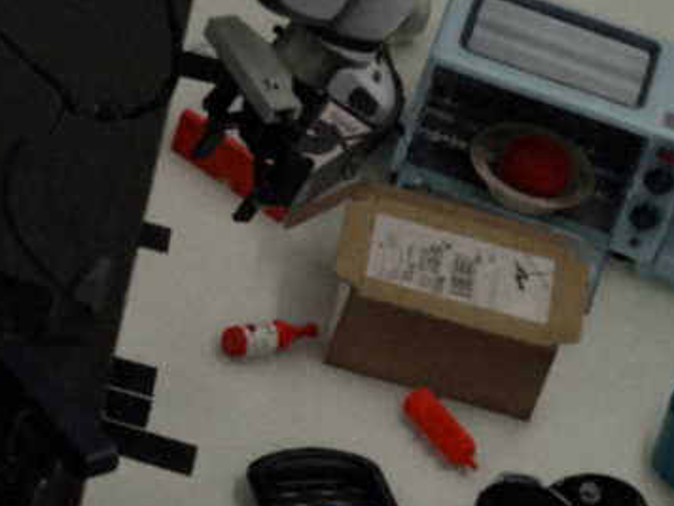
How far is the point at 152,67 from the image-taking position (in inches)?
254.64

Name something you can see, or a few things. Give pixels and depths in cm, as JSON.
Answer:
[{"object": "red squeeze bottle", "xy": [455, 440], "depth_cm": 477.8}, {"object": "red sauce bottle", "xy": [273, 342], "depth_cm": 483.6}, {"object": "brown cardboard box", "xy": [398, 271], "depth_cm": 483.7}]

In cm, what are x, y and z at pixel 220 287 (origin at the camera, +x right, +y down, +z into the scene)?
(-12.8, 3.7, 491.9)

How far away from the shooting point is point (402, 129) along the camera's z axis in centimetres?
436.6

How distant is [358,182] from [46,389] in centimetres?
106.8

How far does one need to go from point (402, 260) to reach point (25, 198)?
55.65 inches

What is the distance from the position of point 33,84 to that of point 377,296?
1657mm

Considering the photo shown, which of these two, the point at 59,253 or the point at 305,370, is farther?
the point at 59,253

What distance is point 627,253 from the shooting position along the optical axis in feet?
16.742

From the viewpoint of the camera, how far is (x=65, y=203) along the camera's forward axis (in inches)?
243.45

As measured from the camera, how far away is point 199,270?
4.932 m

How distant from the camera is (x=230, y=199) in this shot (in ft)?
16.530

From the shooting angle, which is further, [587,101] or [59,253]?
[59,253]

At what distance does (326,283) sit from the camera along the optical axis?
497.2 cm

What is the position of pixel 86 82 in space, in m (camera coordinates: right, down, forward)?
(-0.358, -0.243, 6.400)

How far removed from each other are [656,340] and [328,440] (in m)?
0.471

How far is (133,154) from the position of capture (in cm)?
630.5
